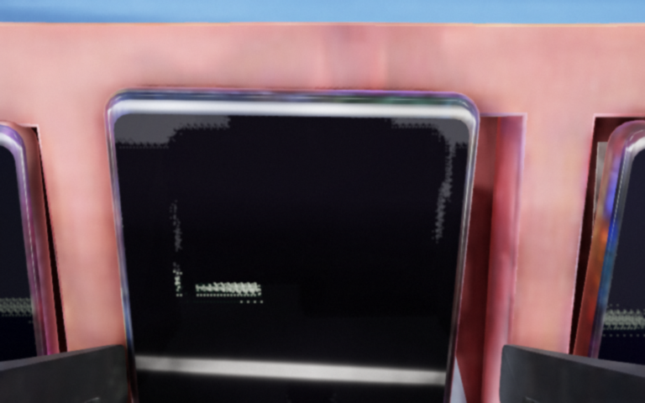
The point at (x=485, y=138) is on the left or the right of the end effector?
Right
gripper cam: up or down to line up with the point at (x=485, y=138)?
Up
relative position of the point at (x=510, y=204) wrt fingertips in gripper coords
0.046 m right, then 0.039 m up, then 0.007 m forward
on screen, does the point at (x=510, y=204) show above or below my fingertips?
Above
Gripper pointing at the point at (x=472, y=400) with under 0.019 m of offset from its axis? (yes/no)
No
